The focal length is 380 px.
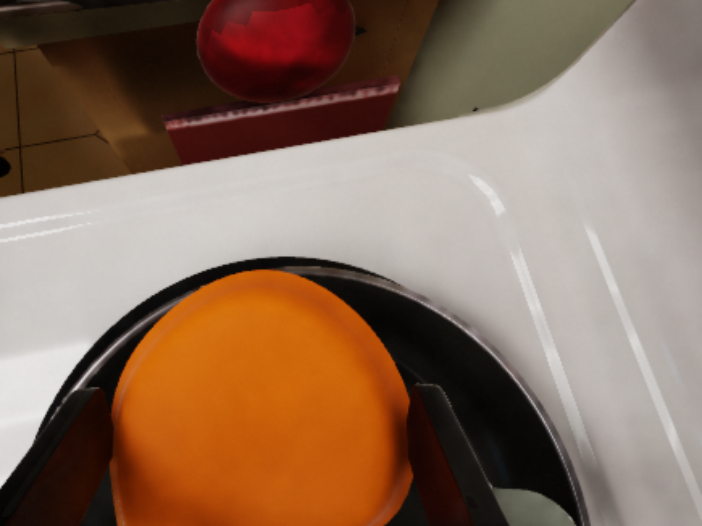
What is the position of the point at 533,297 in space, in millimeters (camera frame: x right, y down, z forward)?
(93, 20, 218)

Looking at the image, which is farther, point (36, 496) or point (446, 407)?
point (446, 407)

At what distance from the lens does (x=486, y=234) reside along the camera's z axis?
228 mm

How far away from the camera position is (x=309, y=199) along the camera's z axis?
214 mm

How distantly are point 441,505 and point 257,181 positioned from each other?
0.174m

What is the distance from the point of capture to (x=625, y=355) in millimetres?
210

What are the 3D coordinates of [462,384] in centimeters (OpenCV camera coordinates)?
(4.7, 5.5, 17.5)

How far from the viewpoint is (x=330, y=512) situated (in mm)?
83

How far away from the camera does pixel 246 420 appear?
3.39 inches

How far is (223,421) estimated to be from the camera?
0.276ft

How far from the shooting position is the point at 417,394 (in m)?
0.094

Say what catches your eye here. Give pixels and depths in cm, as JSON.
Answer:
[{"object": "shiny red container", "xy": [244, 39], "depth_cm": 35.3}]

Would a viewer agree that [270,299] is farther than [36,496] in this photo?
Yes

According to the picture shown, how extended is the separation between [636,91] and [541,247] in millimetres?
77

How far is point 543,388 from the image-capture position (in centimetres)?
20.7

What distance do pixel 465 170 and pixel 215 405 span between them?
196 mm

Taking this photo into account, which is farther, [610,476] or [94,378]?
[610,476]

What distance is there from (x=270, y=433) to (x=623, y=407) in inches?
7.63
